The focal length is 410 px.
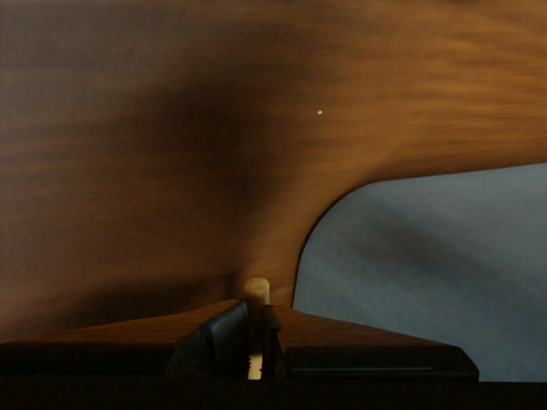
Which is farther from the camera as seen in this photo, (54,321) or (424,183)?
(424,183)

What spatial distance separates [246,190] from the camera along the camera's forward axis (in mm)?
134

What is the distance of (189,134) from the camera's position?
116 mm

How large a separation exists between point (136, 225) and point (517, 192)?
15.0cm

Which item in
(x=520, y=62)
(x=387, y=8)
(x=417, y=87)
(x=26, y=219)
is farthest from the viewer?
(x=520, y=62)

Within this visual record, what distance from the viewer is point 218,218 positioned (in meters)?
0.133

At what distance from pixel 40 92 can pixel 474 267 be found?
0.121 meters

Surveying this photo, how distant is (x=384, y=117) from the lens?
150 millimetres

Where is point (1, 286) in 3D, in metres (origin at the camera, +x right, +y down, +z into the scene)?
(-0.072, 0.022, 0.108)

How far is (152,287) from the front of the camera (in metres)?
0.131

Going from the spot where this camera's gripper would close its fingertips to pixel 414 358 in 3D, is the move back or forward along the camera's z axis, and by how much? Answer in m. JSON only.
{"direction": "back", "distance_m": 0.076}

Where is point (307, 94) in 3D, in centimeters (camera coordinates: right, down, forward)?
(1.1, -3.5, 13.0)

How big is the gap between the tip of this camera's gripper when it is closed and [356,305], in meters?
0.034

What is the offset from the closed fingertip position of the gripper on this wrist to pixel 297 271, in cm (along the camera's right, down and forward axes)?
(1.4, -0.9, 4.0)

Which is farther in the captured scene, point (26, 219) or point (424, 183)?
point (424, 183)

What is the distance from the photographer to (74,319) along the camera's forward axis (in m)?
0.123

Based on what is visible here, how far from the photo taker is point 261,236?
145 millimetres

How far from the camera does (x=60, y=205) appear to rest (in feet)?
0.352

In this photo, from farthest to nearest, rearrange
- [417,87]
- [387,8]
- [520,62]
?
1. [520,62]
2. [417,87]
3. [387,8]

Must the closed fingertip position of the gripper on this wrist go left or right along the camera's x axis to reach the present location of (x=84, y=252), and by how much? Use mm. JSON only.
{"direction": "left", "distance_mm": 49}

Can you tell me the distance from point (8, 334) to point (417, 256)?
0.120 meters

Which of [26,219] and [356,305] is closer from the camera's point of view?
[26,219]

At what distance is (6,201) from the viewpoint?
101 mm

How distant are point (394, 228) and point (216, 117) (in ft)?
0.221

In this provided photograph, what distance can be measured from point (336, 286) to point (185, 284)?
0.051 m

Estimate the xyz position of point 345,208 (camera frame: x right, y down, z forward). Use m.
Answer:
(0.026, 0.001, 0.149)

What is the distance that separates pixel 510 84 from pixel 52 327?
198 millimetres
